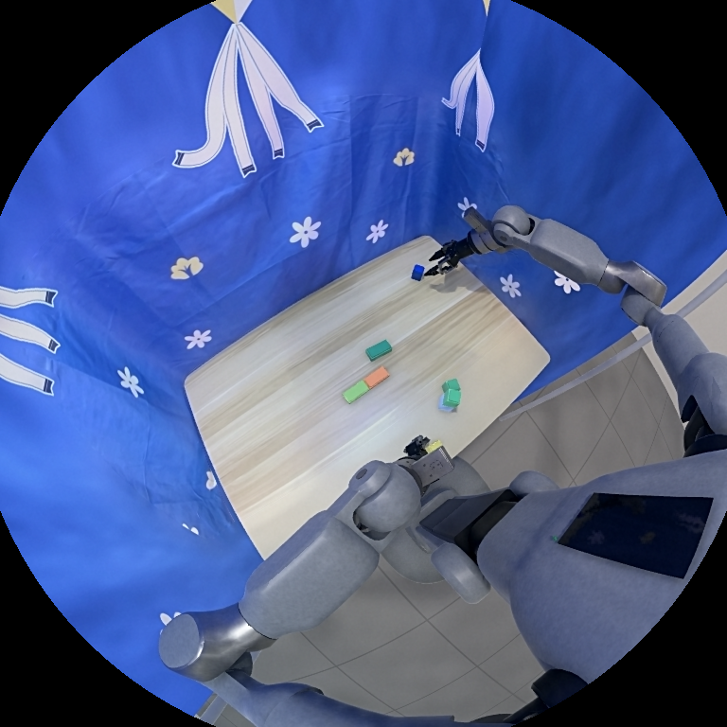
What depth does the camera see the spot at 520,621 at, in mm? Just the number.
144

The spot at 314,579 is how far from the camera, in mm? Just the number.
232

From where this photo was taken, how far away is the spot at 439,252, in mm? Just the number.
737

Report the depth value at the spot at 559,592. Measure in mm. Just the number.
124

